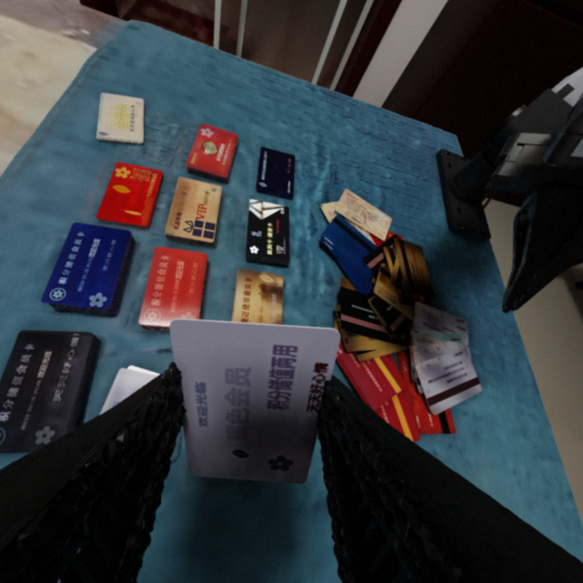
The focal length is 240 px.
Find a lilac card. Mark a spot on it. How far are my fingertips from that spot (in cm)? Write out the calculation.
Where the fingertips would meet: at (252, 379), depth ≈ 9.7 cm
Lilac card: at (270, 437), depth ≈ 9.9 cm
Forward = object depth − fingertip depth = 9.9 − 9.7 = 0.2 cm
Right of the fingertips ≈ 0.7 cm
Down from the fingertips ≈ 2.5 cm
Straight-line distance = √(forward² + right² + down²) = √(0.2² + 0.7² + 2.5²) = 2.6 cm
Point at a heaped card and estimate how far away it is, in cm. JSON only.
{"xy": [435, 426], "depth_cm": 26.7}
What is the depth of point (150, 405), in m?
0.064
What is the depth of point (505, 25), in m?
1.039
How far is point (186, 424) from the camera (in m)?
0.097
